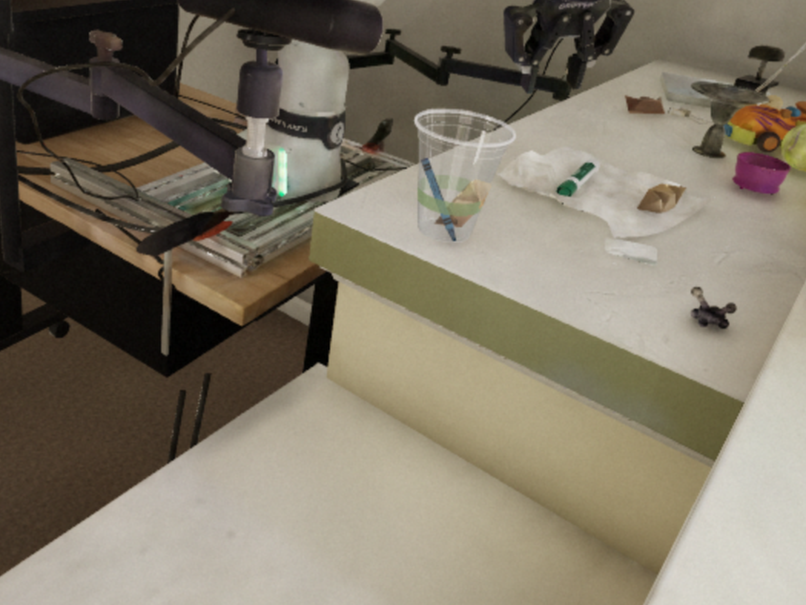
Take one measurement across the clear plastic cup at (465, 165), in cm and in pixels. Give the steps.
Physical span ≈ 12.8 cm
Edge pixels: (465, 110), (465, 241)
Apparent span = 241 - 110 = 131 px
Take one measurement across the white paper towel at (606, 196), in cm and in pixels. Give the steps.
Physical span ≈ 19.2 cm
Edge pixels: (509, 162), (679, 222)
Apparent span = √((679 - 509)² + (222 - 162)²) = 180 px
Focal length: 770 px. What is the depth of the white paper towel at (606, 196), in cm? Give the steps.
Distance = focal length × physical span / apparent span = 770 × 19.2 / 180 = 82.1 cm
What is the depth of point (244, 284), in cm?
106.7
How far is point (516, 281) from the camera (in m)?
0.683
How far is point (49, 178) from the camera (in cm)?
129.8
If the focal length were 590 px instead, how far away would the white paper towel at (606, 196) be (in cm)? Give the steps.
Distance = focal length × physical span / apparent span = 590 × 19.2 / 180 = 62.9 cm
